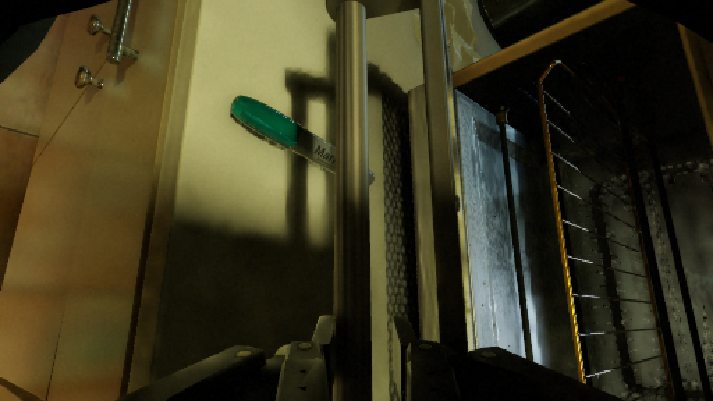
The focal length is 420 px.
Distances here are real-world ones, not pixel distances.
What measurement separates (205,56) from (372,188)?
6.97 inches

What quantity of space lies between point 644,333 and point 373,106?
401mm

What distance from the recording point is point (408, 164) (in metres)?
0.431

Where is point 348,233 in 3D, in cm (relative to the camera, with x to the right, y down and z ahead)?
(-0.3, 1.4, 17.8)

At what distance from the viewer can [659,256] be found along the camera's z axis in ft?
1.573

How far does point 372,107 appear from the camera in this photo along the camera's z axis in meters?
0.411

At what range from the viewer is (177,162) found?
26.2 cm

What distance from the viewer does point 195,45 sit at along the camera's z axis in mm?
286

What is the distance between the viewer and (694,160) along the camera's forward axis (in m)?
0.467

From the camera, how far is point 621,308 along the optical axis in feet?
1.626

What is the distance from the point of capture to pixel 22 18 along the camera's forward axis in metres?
0.014

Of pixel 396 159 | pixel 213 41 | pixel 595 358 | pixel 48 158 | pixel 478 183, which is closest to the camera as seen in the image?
pixel 213 41

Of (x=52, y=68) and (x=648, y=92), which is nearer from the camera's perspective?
(x=648, y=92)

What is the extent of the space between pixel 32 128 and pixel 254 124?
1001 millimetres

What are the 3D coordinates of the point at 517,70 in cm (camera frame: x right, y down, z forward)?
(13.8, -11.2, 35.8)

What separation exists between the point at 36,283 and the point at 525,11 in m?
0.787

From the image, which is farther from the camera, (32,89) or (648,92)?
(32,89)
